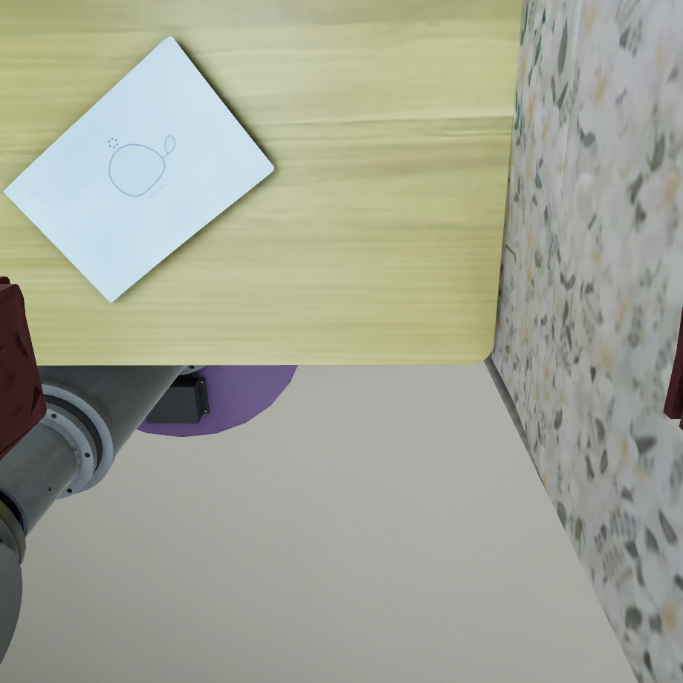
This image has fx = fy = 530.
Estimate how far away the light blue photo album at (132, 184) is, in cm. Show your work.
True size ≈ 22.4 cm
Edges: (61, 252), (222, 101)
Apparent size = √((222 - 61)² + (252 - 101)²) = 221 px
Depth = focal length · true size / apparent size = 530 · 22.4 / 221 = 53.7 cm
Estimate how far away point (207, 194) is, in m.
0.510
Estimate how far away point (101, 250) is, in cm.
53.2
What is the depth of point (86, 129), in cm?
49.3
